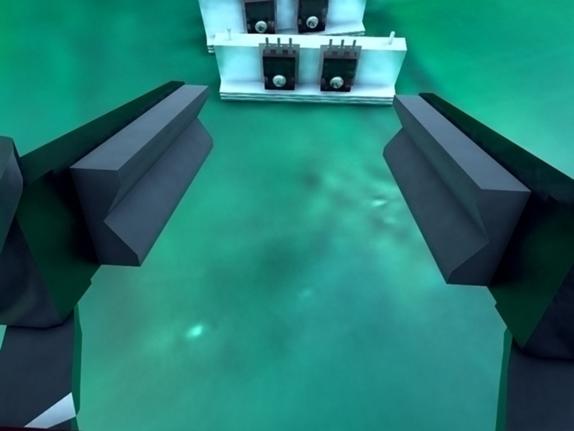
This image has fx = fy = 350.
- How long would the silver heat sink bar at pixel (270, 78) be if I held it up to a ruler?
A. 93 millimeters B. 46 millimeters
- A.
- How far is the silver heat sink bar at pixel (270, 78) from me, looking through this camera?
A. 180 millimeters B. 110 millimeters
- A.
